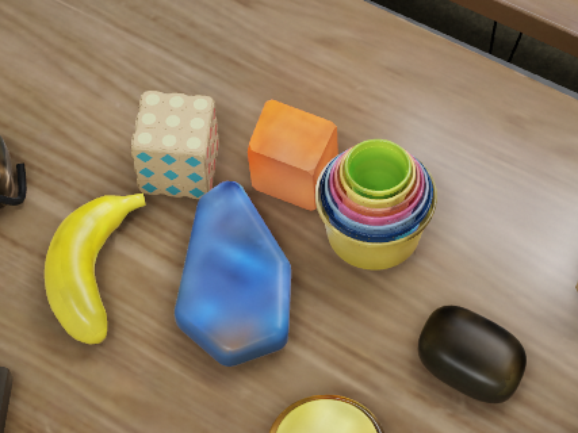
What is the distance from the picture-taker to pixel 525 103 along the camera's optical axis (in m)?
1.030

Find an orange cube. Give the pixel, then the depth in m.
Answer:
(279, 146), 0.942 m

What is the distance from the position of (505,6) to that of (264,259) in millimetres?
303

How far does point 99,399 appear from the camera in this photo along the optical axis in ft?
2.929

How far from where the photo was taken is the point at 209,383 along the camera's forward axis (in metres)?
0.899

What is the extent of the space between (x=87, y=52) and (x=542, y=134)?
15.07 inches

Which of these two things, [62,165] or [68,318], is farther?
[62,165]

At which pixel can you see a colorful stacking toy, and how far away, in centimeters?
[372, 200], 88.8 centimeters

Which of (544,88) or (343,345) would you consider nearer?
(343,345)

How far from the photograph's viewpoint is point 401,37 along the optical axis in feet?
3.506

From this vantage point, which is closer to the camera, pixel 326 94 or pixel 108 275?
pixel 108 275

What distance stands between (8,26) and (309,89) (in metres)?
0.267

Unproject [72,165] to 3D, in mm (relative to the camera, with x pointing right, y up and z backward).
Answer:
(-172, 40, -1001)

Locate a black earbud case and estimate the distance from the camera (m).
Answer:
(462, 345), 0.881 m

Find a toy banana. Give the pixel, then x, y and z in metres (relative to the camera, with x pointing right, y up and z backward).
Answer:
(80, 301), at (-0.148, -0.060, -0.898)

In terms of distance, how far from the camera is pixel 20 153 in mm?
1008

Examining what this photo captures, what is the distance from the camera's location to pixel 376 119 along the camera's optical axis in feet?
3.354

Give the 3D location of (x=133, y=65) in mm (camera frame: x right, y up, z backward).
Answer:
(-130, 126, -1056)

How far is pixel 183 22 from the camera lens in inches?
42.54

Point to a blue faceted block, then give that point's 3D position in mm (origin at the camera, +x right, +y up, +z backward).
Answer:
(253, 302), at (-25, -61, -903)

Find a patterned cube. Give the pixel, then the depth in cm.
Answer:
[173,141], 94.2 cm

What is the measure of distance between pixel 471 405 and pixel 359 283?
12.4cm

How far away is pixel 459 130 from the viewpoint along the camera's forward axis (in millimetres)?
1016
